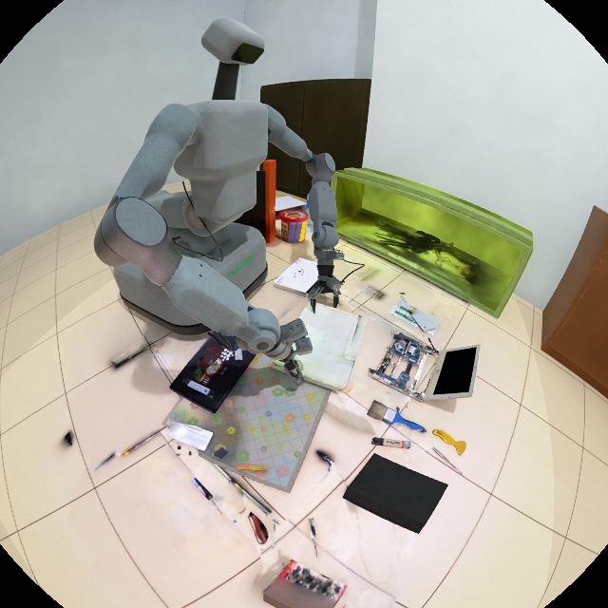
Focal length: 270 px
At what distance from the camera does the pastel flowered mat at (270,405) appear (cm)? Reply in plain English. Maybe 76.2 centimetres.
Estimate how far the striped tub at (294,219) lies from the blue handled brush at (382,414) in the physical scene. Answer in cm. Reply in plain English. I'd say 113.7 centimetres.
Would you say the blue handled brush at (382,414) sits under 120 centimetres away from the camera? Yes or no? Yes.
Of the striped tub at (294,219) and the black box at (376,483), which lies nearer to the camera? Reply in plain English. The black box is nearer.
